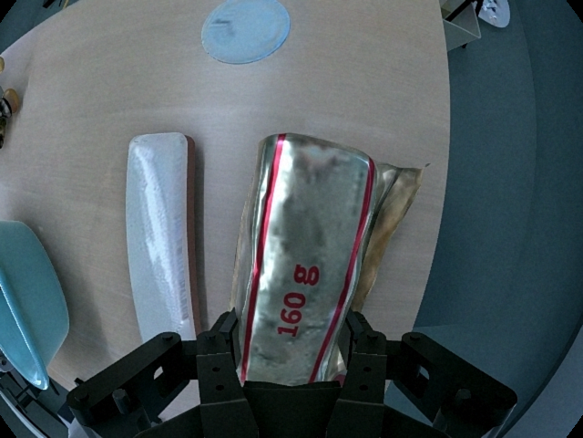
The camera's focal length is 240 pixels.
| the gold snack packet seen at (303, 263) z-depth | 0.095 meters |
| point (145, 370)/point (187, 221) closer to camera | point (145, 370) |
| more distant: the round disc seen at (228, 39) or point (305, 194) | the round disc seen at (228, 39) |
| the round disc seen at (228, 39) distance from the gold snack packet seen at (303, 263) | 0.162 meters |
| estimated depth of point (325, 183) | 0.092 meters |
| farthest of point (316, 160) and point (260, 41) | point (260, 41) |
